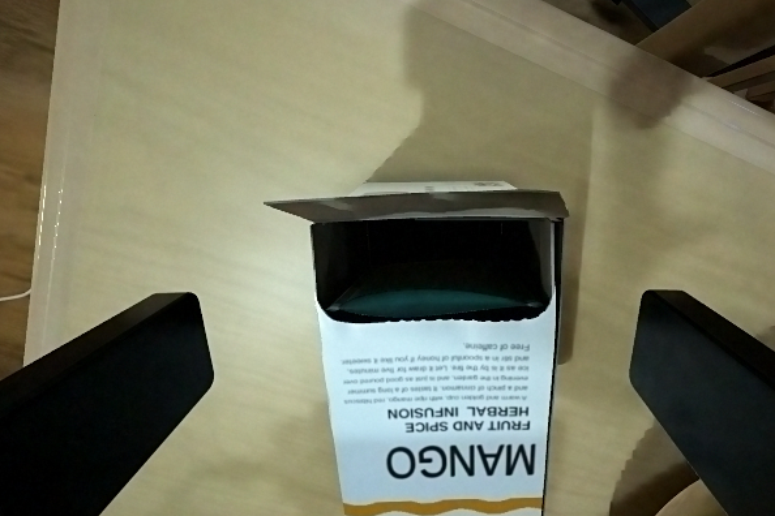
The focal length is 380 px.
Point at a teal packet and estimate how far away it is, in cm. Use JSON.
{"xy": [406, 288], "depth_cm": 11.1}
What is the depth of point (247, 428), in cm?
22.3
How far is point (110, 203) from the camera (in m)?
0.183
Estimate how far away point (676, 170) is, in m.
0.183
